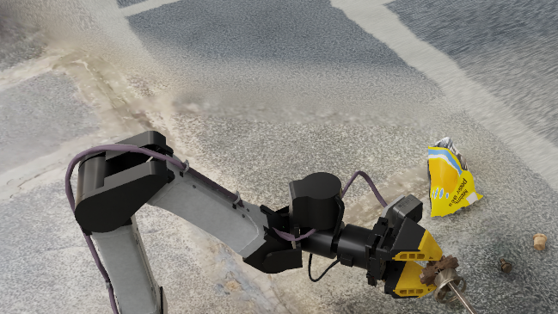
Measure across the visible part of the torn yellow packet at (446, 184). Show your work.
Actual size: about 13.2 cm
Edges: (428, 146), (459, 210)
Apparent size = sqrt((459 - 428)^2 + (210 - 146)^2) = 71 px
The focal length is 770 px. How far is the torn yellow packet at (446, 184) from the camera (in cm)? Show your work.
Depth = focal length * actual size / apparent size = 770 * 13.2 / 71 = 143.2 cm
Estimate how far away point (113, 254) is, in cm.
102.5
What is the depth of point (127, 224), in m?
0.985
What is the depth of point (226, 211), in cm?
102.0
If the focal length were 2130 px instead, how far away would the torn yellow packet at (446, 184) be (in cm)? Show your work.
Depth = focal length * actual size / apparent size = 2130 * 13.2 / 71 = 396.0 cm
